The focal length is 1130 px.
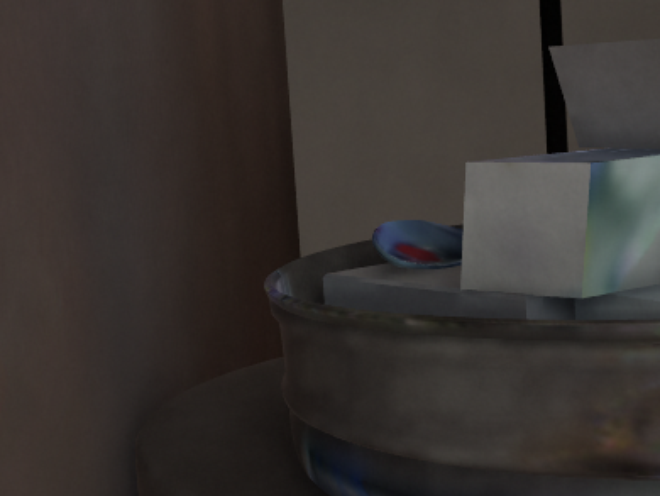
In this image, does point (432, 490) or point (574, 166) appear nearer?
point (432, 490)

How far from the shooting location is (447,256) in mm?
583

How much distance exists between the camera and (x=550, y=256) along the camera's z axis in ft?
1.51

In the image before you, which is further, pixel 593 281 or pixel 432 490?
pixel 593 281

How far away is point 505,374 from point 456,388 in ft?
0.07

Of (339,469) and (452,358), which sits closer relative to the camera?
(452,358)

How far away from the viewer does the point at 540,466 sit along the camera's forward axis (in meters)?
0.38

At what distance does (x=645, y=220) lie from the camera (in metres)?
0.46

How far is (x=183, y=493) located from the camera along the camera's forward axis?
51.3 cm

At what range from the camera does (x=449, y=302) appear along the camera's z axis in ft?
1.66

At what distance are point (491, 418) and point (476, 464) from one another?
17 mm

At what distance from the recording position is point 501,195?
1.544ft

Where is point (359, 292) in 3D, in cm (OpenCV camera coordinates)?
(1.5, 2.2, 55.5)

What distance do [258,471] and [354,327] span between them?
0.13m

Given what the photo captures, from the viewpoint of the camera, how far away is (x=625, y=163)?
444 mm

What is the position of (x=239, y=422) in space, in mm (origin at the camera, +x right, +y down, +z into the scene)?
(-48, 93, 613)

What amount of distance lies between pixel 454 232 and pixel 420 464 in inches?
7.69
